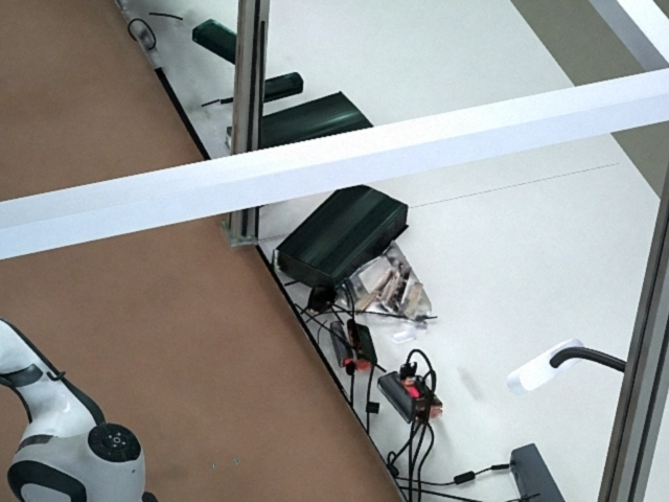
the dark green power supply seen at <342, 223> observed depth ... 4.5 m
estimated 3D distance, the dark green power supply seen at <342, 223> to the surface at <500, 356> ... 0.4 m
the surface at <616, 120> camera distance ... 2.8 m
